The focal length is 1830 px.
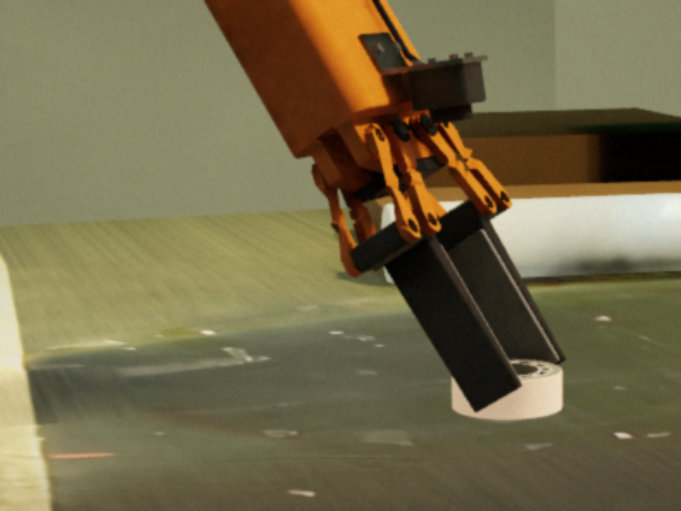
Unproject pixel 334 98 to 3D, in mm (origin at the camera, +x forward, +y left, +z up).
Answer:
(702, 2, 60)

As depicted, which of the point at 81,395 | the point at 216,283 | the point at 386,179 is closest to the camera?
the point at 386,179

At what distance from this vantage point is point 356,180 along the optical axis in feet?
2.351

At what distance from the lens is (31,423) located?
1.036 metres

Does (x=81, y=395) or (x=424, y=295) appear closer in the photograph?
(x=424, y=295)

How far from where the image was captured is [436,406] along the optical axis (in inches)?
41.54

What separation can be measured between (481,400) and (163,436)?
33.1cm

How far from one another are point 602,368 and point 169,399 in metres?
0.274

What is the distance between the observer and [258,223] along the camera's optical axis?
1931 millimetres

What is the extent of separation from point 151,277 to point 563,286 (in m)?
0.356

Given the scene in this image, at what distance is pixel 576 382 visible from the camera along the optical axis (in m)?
1.111

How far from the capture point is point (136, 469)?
0.930 metres

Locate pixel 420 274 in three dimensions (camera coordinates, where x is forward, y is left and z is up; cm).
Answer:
(70.7, -3.1, -0.7)

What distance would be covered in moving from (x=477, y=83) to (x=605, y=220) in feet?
2.604

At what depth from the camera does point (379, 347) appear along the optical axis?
48.74 inches

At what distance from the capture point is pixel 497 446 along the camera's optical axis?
95.9 cm

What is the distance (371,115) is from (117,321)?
0.675 m

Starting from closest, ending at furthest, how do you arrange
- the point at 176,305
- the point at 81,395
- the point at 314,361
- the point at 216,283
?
the point at 81,395 < the point at 314,361 < the point at 176,305 < the point at 216,283

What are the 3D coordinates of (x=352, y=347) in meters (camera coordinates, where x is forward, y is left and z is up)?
(1.240, -0.008, -0.062)

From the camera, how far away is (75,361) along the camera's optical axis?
1213mm

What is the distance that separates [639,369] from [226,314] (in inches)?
14.23

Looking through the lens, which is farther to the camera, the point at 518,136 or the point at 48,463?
the point at 518,136

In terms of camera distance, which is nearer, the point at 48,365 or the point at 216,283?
the point at 48,365
